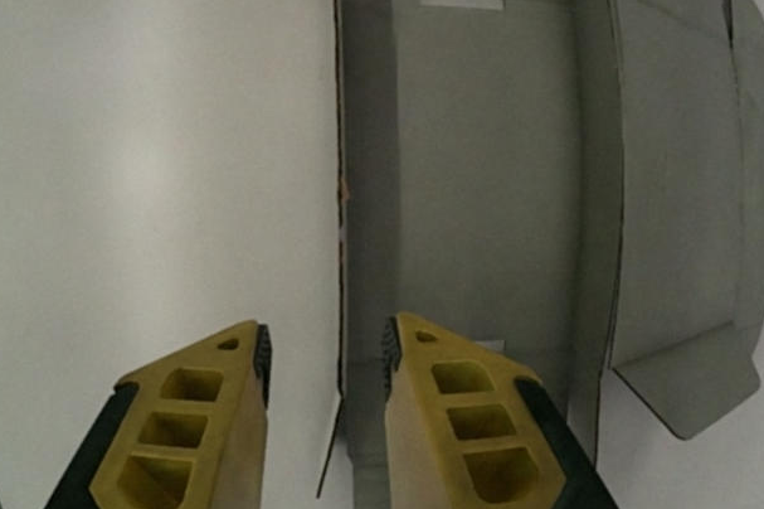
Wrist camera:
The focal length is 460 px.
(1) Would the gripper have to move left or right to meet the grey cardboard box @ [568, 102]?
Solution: right
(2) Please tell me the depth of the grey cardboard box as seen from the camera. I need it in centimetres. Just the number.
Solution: 16.2
